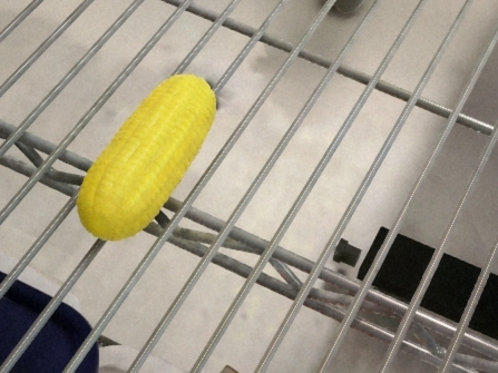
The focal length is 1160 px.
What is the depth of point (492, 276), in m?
1.281
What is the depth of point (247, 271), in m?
0.487
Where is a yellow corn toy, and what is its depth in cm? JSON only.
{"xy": [110, 199], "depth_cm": 44.0}
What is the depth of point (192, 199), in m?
0.477
